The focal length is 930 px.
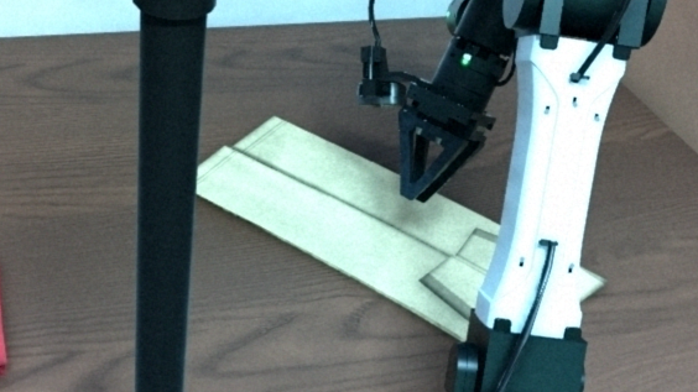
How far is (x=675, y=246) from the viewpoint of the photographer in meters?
1.042

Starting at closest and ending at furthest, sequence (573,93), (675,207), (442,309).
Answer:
(573,93), (442,309), (675,207)

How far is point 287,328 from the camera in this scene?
84.7cm

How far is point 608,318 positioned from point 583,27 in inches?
16.16

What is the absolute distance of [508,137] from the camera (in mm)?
1160

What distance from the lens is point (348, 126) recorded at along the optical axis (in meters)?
1.121

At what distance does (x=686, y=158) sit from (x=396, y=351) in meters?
0.548

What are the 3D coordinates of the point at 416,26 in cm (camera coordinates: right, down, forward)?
(9.7, -24.5, 135.3)

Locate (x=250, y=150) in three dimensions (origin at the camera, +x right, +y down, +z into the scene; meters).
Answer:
(-0.109, -0.051, 1.034)

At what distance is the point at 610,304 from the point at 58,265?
1.778 feet

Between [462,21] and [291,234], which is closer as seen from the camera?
[462,21]

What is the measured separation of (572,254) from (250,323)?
0.336m

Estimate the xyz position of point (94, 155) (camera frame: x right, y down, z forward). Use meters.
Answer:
(-0.273, -0.044, 0.997)

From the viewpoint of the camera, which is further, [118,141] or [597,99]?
[118,141]

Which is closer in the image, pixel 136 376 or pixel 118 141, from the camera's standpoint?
pixel 136 376

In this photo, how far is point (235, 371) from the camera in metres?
0.798

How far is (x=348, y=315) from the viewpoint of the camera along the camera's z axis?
34.36 inches

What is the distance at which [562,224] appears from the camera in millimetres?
612

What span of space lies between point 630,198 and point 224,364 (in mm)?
548

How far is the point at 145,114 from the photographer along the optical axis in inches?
14.26

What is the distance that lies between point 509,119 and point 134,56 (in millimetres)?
480

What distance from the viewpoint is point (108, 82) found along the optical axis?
1.110 meters

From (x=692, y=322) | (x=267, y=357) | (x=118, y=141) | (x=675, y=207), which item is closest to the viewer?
(x=267, y=357)
